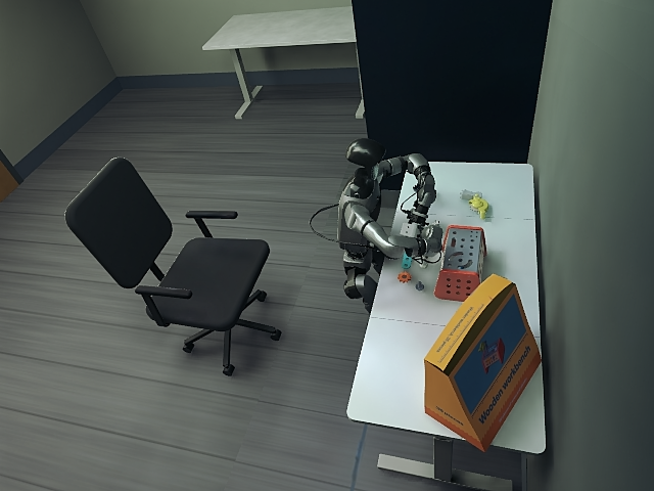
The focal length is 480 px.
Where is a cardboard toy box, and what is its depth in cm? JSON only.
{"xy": [487, 391], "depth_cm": 140.0}
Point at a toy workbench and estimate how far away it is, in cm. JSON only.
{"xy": [456, 291], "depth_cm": 176.6}
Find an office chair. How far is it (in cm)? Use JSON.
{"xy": [215, 277], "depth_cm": 242.9}
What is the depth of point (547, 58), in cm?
224.2
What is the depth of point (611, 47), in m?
1.071
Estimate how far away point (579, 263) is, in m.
1.226
